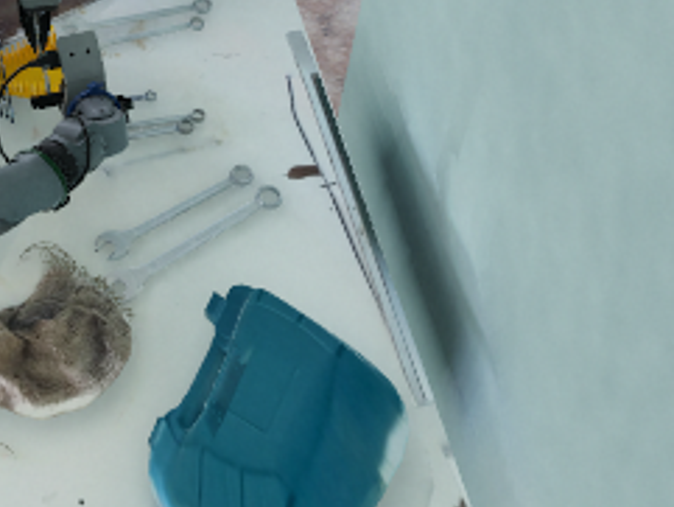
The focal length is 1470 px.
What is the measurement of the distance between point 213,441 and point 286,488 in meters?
0.09

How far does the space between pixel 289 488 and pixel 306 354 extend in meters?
0.16

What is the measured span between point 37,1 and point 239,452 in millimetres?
612

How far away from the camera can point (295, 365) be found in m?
1.58

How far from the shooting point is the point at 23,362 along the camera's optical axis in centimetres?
159.8

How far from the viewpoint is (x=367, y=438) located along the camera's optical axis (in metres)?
1.58

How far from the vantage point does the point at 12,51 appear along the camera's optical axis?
1.88 metres

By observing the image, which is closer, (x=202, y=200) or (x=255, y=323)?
(x=255, y=323)

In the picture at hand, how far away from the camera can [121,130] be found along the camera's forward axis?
167.0cm

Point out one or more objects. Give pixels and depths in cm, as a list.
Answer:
- teal plastic tool case [269, 455]: 151.6 cm
- wrench [130, 275]: 171.3 cm
- brown burlap rag [76, 365]: 160.5 cm

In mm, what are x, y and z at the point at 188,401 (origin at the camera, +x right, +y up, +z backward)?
(-161, -161, -1584)

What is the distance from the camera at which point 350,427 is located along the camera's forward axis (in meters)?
1.57

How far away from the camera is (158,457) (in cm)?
154.0

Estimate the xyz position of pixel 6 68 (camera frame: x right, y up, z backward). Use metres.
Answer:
(-0.426, 0.239, -1.877)

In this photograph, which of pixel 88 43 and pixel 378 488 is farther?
pixel 88 43

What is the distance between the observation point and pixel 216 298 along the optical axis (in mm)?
1666

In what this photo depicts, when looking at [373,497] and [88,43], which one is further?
[88,43]

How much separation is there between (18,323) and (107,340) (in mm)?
105
